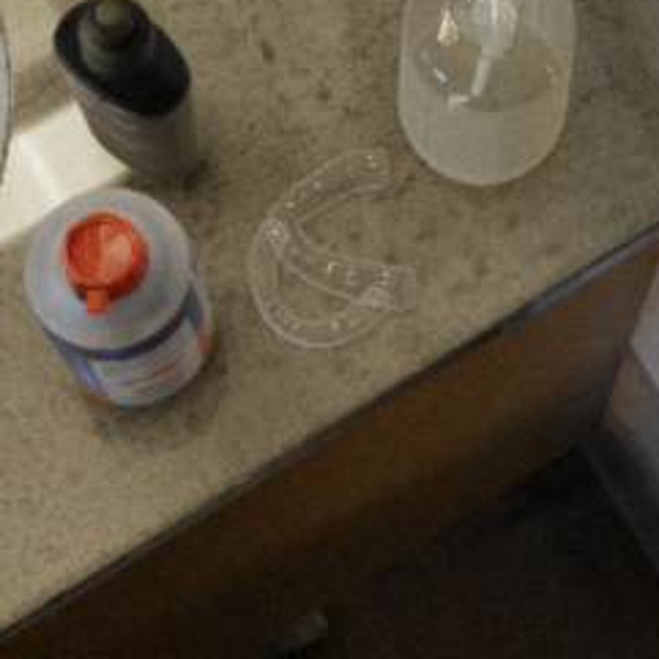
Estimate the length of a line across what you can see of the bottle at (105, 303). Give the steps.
Physical size ≈ 6.3 cm
Opposite edges: (46, 333), (196, 258)
Size in pixels = √((196 - 46)² + (333 - 258)²) = 168 px
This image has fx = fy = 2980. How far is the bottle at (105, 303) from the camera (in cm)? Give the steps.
Distance = focal length × physical size / size in pixels = 2980 × 6.3 / 168 = 111.8 cm
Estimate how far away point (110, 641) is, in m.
1.592
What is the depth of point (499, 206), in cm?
130.0
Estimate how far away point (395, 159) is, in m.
1.302
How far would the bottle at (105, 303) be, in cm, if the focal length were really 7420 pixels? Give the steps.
Distance = focal length × physical size / size in pixels = 7420 × 6.3 / 168 = 278.2 cm
